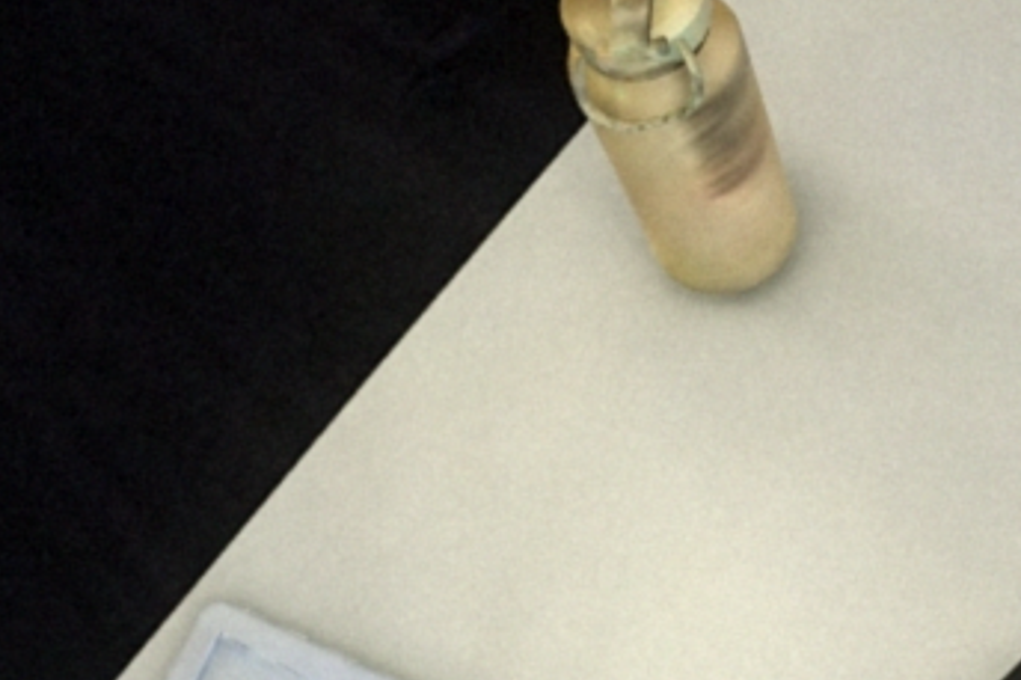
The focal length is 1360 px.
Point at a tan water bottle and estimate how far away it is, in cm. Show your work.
Position in the image: (707, 197)
Opposite edges: (599, 142), (753, 66)
Size in pixels = sqrt((753 - 599)^2 + (142 - 66)^2) = 172 px
Real size: about 8.9 cm
Depth = focal length * real size / size in pixels = 1360 * 8.9 / 172 = 70.4 cm
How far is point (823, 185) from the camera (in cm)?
80.5
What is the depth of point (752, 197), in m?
0.719
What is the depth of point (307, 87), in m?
2.061
